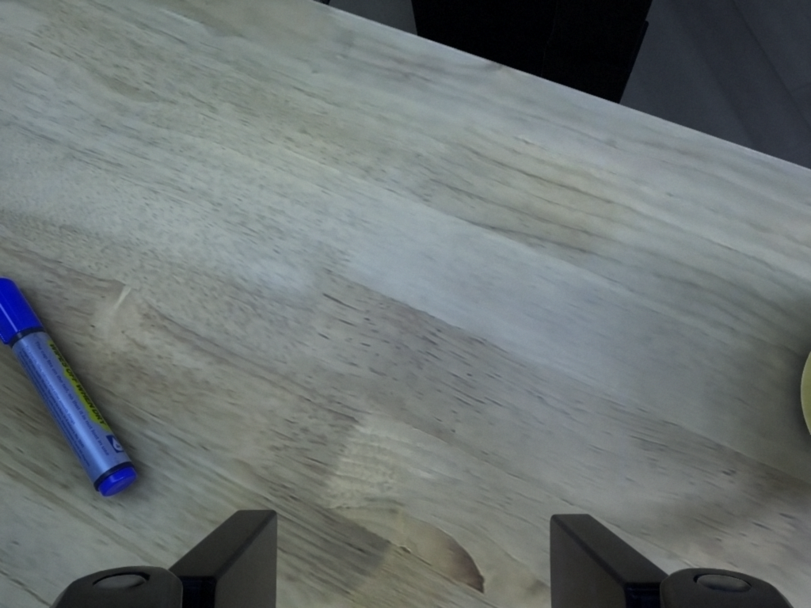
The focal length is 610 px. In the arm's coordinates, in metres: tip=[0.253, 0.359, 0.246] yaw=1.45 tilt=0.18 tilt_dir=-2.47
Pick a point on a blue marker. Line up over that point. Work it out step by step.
Blue marker: pixel (48, 382)
Where the gripper would land: (458, 494)
Error right in the picture ≈ -0.194 m
Error up in the picture ≈ 0.051 m
Picture right, in the arm's axes = (cos(yaw), sin(yaw)) = (cos(1.45), sin(1.45)) = (0.121, 0.993)
Picture up, in the arm's axes = (-sin(yaw), cos(yaw)) = (-0.993, 0.121)
Move = error right × picture right + error up × picture up = -0.194 × (0.121, 0.993) + 0.051 × (-0.993, 0.121) = (-0.074, -0.186) m
Goal = tip + move = (0.253, 0.359) + (-0.074, -0.186) = (0.179, 0.173) m
Distance to move = √((-0.074)² + (-0.186)²) = 0.200 m
Lined up already (within 0.02 m)? 0.200 ≥ 0.02, so no
